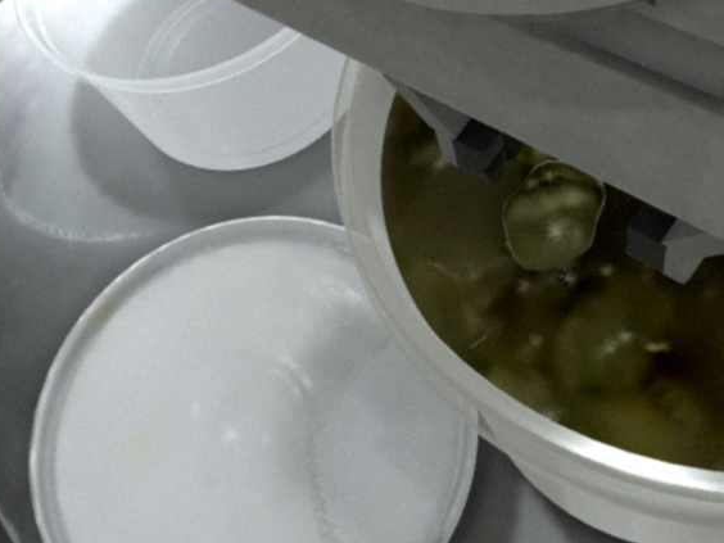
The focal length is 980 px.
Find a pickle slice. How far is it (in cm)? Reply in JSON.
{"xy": [571, 207], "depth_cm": 24.1}
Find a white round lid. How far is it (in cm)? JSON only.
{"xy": [263, 469], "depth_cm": 39.3}
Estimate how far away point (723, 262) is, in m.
0.24
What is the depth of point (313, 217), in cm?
44.5
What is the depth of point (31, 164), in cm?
50.0
